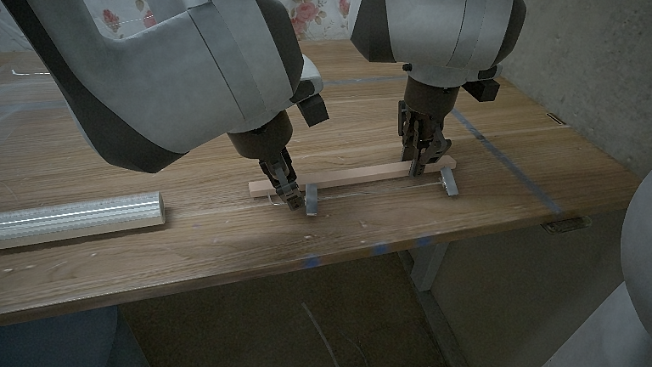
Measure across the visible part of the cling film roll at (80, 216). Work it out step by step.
Real size ≈ 4.3 cm
Edges: (79, 202), (83, 236)
Size in pixels = √((83 − 79)² + (236 − 202)²) = 34 px
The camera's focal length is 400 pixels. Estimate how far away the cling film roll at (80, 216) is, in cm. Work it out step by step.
Depth = focal length × real size / size in pixels = 400 × 4.3 / 34 = 50.6 cm
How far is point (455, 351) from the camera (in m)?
1.324
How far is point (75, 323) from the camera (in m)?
0.847
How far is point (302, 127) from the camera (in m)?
0.764
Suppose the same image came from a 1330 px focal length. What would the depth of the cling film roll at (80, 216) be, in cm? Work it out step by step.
Depth = focal length × real size / size in pixels = 1330 × 4.3 / 34 = 168.2 cm
